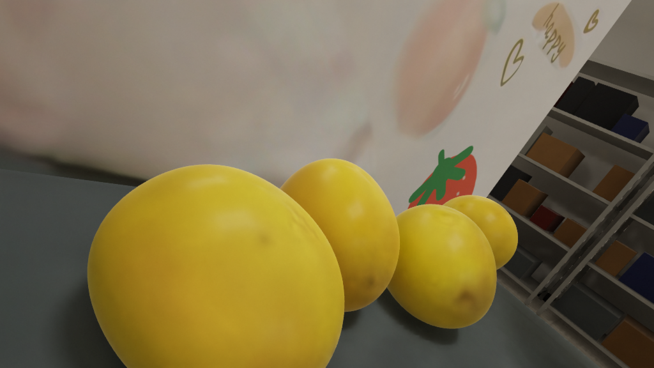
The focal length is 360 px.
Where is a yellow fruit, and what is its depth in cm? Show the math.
Location: (247, 249)
Edges: (87, 266), (339, 266)
Size in pixels = 339 − 87 = 252 px
True size ≈ 7.7 cm
Depth = focal length × true size / size in pixels = 360 × 7.7 / 252 = 11.0 cm
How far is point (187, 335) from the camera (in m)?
0.097
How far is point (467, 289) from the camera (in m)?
0.215
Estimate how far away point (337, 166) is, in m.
0.193
